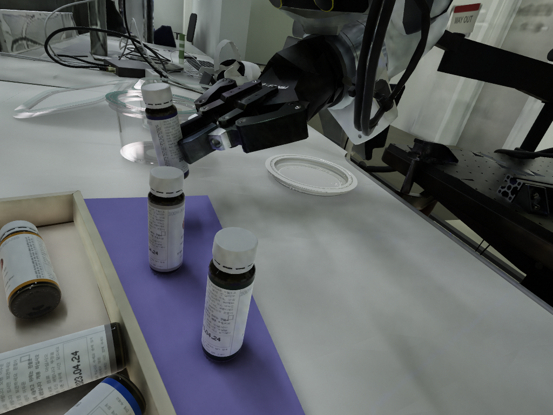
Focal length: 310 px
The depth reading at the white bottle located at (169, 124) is 24 cm.
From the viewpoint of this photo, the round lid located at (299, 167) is 49 cm away.
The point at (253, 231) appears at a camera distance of 31 cm.
